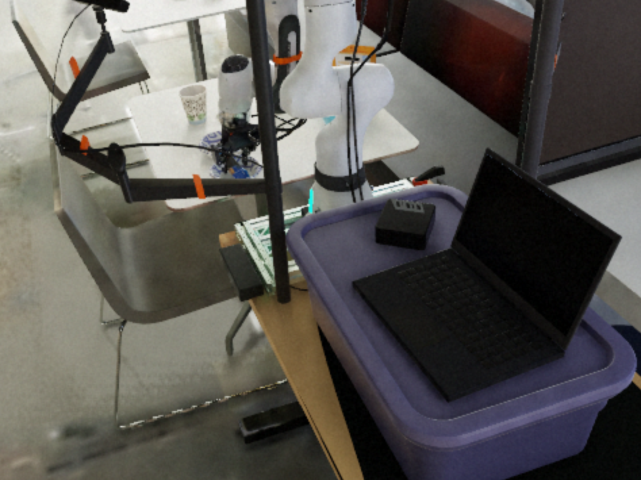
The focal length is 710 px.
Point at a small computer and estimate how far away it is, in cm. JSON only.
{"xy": [396, 222], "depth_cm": 140.2}
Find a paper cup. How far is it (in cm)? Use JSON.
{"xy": [194, 112], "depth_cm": 229.1}
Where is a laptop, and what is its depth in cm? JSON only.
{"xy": [472, 331], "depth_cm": 116.7}
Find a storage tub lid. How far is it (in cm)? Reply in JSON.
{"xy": [568, 380], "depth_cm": 108.2}
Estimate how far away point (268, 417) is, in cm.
218.6
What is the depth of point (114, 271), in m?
2.148
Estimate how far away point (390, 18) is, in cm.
140.0
